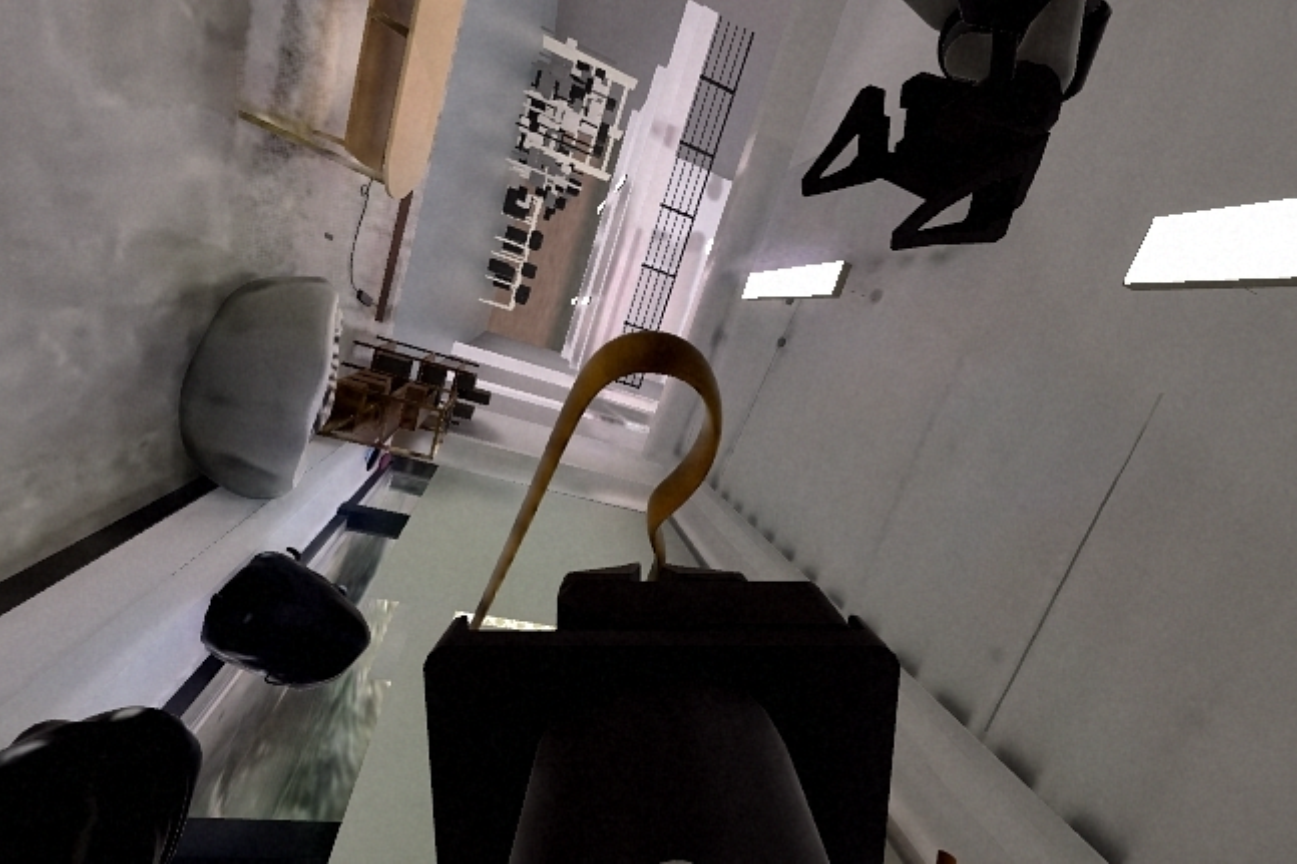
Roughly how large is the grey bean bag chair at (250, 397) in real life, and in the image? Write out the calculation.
True size ≈ 81.5 cm
Endpoints: (228, 490), (281, 276)
Size in pixels = √((281 − 228)² + (490 − 276)²) = 220 px
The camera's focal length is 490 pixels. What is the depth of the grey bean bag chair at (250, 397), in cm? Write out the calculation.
Distance = focal length × true size / size in pixels = 490 × 81.5 / 220 = 181.5 cm
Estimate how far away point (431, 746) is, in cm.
10.7
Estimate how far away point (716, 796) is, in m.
0.073
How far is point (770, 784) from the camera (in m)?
0.080
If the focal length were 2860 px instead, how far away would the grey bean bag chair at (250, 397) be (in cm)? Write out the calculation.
Distance = focal length × true size / size in pixels = 2860 × 81.5 / 220 = 1059.5 cm
